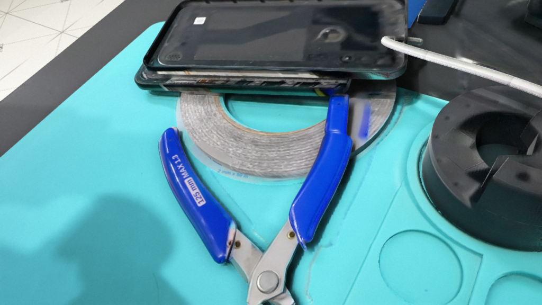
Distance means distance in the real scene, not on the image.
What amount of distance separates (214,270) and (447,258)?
0.347ft

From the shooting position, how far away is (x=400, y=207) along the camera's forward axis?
0.611ft

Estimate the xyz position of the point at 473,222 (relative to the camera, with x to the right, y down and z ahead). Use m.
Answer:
(0.087, 0.030, 0.166)

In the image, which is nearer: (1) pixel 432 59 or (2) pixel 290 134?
(1) pixel 432 59

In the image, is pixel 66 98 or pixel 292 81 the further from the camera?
pixel 66 98

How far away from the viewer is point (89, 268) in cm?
19.1

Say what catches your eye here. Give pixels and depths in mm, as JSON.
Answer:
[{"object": "white cord", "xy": [535, 90], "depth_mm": 152}, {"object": "blue handled cutters", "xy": [225, 248], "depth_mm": 179}]

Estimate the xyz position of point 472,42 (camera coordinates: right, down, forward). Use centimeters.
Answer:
(13.4, -7.3, 25.6)

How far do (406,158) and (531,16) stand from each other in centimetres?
14.5

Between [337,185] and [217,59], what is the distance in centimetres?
10.8

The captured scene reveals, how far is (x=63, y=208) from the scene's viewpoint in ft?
0.70

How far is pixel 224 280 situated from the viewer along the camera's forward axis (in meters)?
0.18

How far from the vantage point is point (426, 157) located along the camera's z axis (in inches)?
7.34

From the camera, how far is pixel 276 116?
0.769ft

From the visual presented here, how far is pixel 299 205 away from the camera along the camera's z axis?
0.18m

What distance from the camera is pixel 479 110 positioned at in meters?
0.18

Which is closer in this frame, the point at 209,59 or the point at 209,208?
the point at 209,208

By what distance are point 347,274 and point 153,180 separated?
11.7cm
